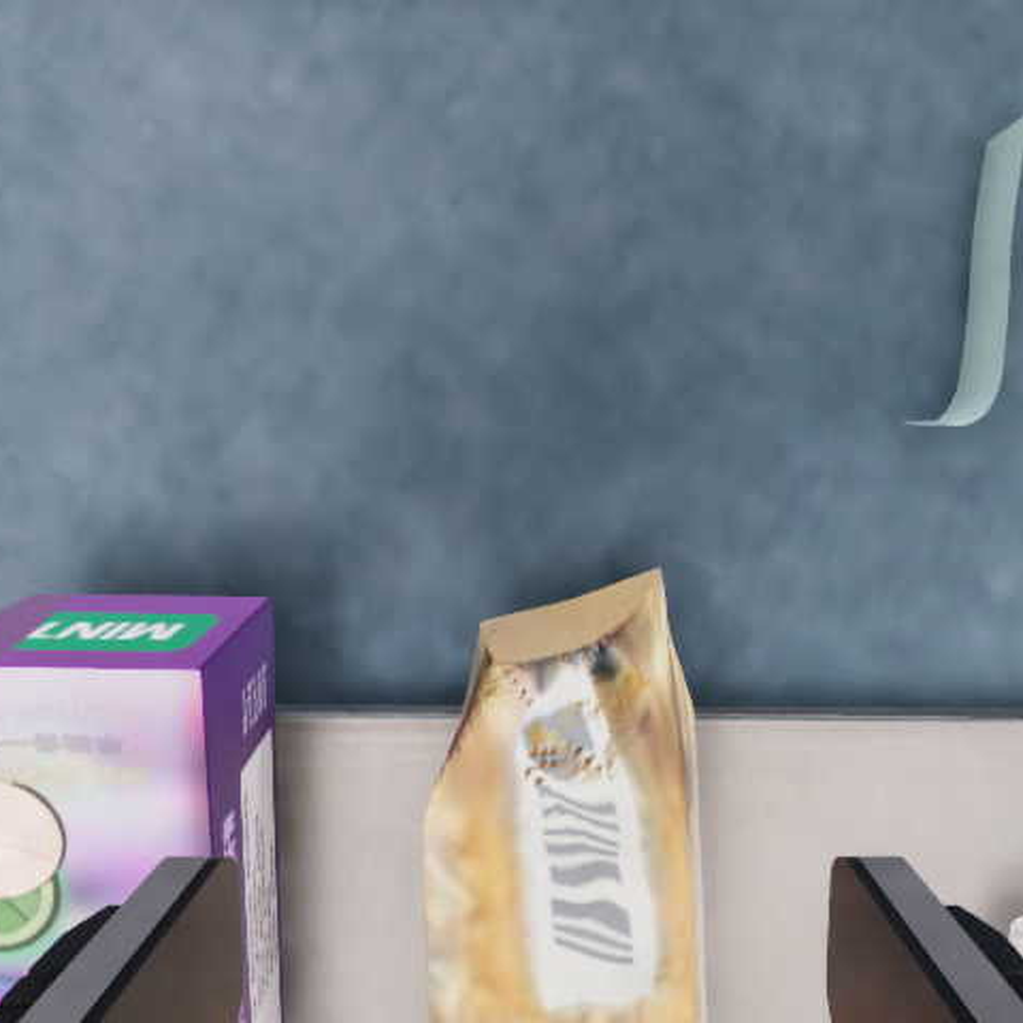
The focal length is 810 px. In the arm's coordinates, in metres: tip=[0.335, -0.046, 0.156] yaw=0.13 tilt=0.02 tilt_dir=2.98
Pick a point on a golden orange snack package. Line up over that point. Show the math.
Golden orange snack package: pixel (612, 845)
Spot straight below the gripper: (544, 731)
Error right in the picture ≈ 0.014 m
Error up in the picture ≈ -0.020 m
Picture right, in the arm's axes = (cos(yaw), sin(yaw)) = (cos(0.13), sin(0.13)) = (0.992, 0.130)
Picture up, in the arm's axes = (-sin(yaw), cos(yaw)) = (-0.130, 0.992)
Move = error right * picture right + error up * picture up = 0.014 * (0.992, 0.130) + (-0.020) * (-0.130, 0.992) = (0.016, -0.018) m
New position = tip + move = (0.335, -0.046) + (0.016, -0.018) = (0.351, -0.064) m
Length of the move = sqrt(0.016^2 + (-0.018)^2) = 0.024 m
Lined up already (within 0.02 m)? 0.024 >= 0.02, so no
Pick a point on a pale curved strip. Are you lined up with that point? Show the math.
Pale curved strip: pixel (996, 214)
Spot straight below the gripper: (544, 731)
Error right in the picture ≈ 0.098 m
Error up in the picture ≈ 0.104 m
Picture right, in the arm's axes = (cos(yaw), sin(yaw)) = (cos(0.13), sin(0.13)) = (0.992, 0.130)
Picture up, in the arm's axes = (-sin(yaw), cos(yaw)) = (-0.130, 0.992)
Move = error right * picture right + error up * picture up = 0.098 * (0.992, 0.130) + 0.104 * (-0.130, 0.992) = (0.084, 0.116) m
New position = tip + move = (0.335, -0.046) + (0.084, 0.116) = (0.419, 0.070) m
Length of the move = sqrt(0.084^2 + 0.116^2) = 0.143 m
Lined up (within 0.02 m)? 0.143 >= 0.02, so no
